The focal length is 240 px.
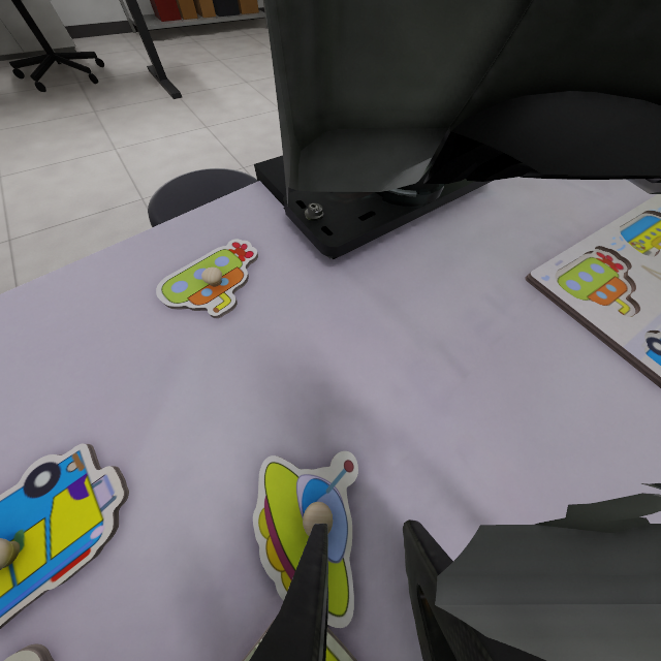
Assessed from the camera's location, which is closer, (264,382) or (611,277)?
(264,382)

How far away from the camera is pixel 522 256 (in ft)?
0.66

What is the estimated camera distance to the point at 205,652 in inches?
3.61

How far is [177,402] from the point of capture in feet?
0.44

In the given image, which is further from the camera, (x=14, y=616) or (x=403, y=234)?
(x=403, y=234)

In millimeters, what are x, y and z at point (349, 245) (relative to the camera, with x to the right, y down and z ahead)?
(14, -61, 174)

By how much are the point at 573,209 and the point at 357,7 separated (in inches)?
13.16

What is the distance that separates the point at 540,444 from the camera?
132mm

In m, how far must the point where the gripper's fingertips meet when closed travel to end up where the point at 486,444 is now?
0.09

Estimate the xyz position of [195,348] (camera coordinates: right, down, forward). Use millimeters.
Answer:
(-82, 11, 149)

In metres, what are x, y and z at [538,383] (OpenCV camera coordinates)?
(0.126, 0.032, 0.148)

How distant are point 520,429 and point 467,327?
0.07 metres

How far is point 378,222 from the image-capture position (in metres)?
0.18

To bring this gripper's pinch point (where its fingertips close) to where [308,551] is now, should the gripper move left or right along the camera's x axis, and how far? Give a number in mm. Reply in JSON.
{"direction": "left", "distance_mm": 18}

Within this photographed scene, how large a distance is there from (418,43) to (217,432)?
5.82 inches

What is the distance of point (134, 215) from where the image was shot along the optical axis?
1.28m

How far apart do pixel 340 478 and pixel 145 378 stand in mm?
121

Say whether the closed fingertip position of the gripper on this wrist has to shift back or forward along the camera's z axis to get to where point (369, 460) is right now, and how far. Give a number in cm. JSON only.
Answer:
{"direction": "forward", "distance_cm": 4.0}

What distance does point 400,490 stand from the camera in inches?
4.68

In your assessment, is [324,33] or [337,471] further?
[337,471]

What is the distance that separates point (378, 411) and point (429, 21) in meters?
0.14

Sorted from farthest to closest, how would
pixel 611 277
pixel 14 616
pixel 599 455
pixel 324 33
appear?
pixel 611 277 > pixel 599 455 > pixel 14 616 > pixel 324 33

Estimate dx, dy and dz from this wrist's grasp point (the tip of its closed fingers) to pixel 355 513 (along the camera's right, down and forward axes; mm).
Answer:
(0, 14, 29)

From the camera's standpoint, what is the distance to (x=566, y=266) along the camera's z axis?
19.3cm

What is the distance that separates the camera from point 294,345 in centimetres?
15.3

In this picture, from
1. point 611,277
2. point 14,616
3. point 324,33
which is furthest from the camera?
point 611,277

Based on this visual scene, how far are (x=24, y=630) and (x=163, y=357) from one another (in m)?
0.11
